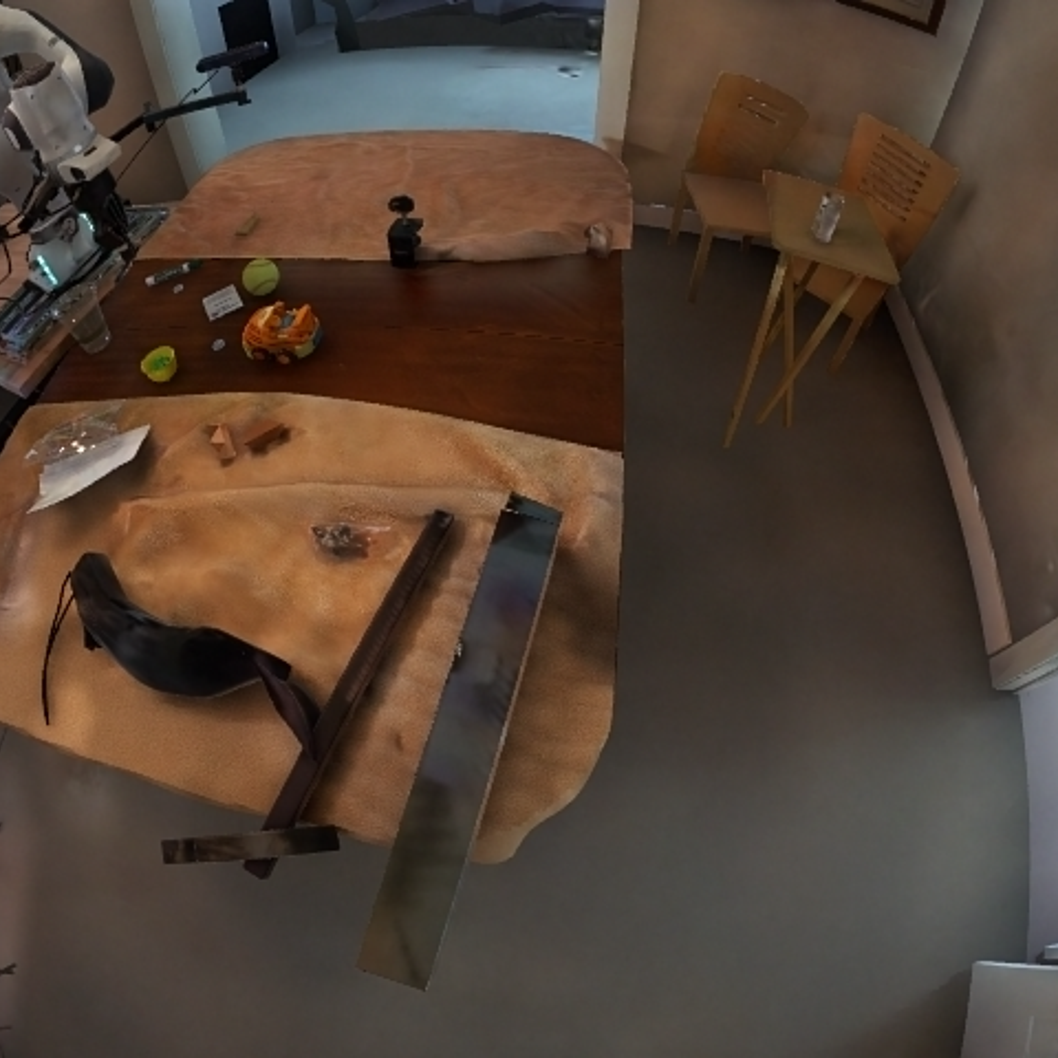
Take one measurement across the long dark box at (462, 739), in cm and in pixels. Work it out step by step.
True span ≈ 6.5 cm
Endpoints: (429, 729), (501, 751)
Span in the image = √((501 - 429)² + (751 - 729)²) = 75 px
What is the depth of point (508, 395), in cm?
80.9
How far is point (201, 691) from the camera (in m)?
0.550
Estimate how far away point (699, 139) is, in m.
1.817
